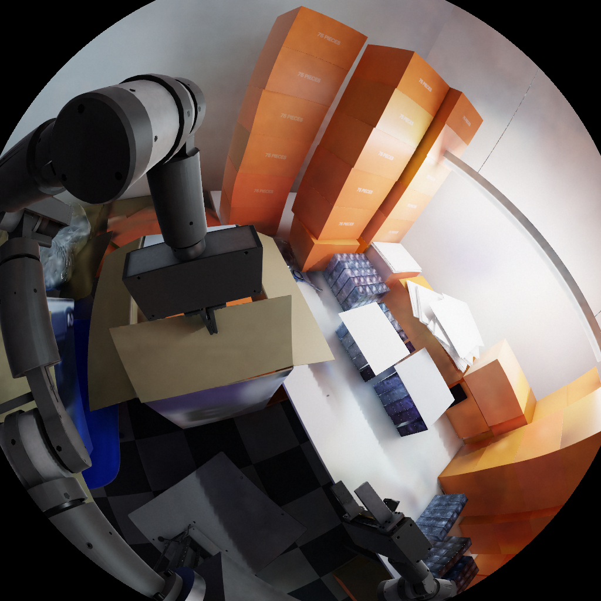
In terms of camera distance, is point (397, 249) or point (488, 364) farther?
point (397, 249)

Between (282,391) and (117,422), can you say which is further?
(282,391)

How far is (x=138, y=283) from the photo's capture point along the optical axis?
0.198 m

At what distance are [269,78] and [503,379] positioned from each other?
4.217 feet

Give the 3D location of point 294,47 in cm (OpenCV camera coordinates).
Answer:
(-1.9, -77.1, 39.3)

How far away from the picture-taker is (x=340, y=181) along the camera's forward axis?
0.747m

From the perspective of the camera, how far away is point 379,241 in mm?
1060

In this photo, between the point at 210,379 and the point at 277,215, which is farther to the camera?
the point at 277,215

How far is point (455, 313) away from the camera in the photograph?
2.766 ft

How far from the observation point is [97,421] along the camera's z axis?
0.555 meters

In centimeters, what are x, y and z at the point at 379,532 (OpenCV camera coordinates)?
(11.4, 33.5, 19.6)

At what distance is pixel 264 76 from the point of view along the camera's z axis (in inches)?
19.37

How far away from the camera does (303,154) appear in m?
0.779

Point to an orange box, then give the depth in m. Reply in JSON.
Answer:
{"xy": [496, 405], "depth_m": 0.584}

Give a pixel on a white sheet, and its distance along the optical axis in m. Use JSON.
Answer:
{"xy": [428, 389], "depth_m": 0.682}

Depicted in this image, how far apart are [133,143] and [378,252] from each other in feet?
3.449

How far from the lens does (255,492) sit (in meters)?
0.719

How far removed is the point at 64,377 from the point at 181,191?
71.9cm

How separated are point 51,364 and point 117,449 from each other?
0.786 metres
